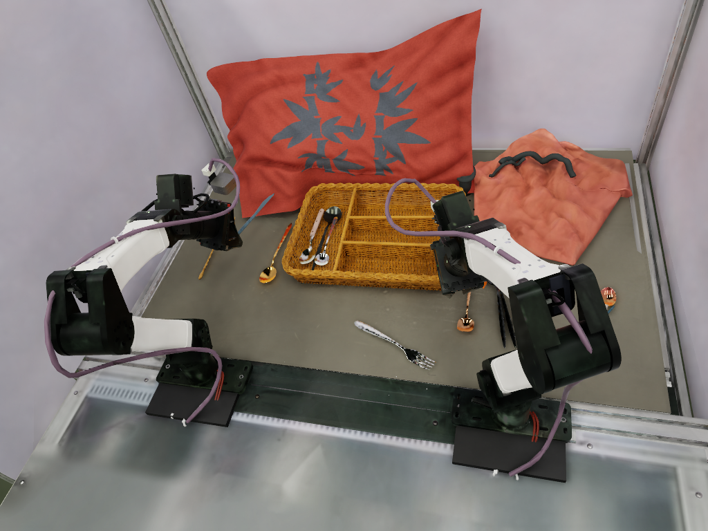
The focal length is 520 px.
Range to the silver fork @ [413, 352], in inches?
41.1 in
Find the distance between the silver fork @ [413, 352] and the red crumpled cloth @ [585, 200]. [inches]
21.4 in
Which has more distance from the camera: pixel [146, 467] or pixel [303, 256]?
pixel [303, 256]
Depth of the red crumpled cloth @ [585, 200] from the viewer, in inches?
47.0 in
